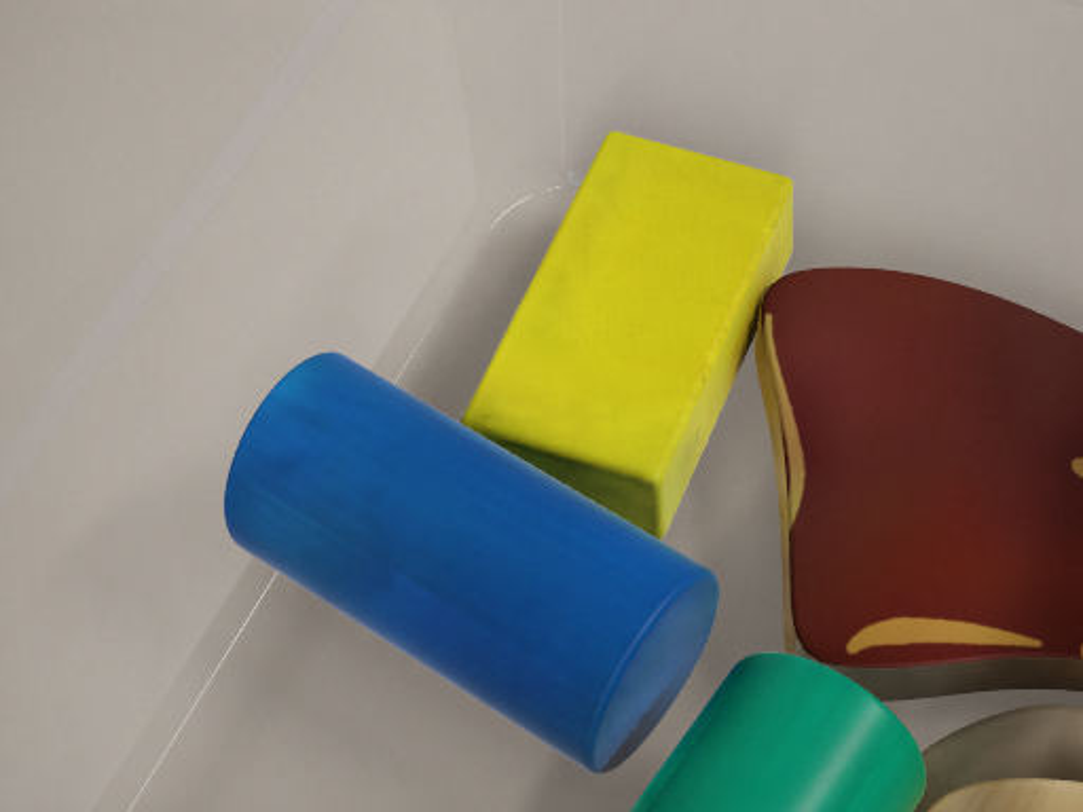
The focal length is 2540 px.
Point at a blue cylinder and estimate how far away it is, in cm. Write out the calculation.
Location: (301, 485)
Opposite edges: (245, 428), (680, 689)
Size in pixels = sqrt((680 - 245)^2 + (689 - 428)^2) = 507 px
Actual size ≈ 6.5 cm
Distance = focal length * actual size / size in pixels = 2540 * 6.5 / 507 = 32.6 cm
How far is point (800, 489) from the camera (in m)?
0.34
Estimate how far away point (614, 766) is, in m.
0.32
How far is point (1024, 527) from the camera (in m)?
0.34
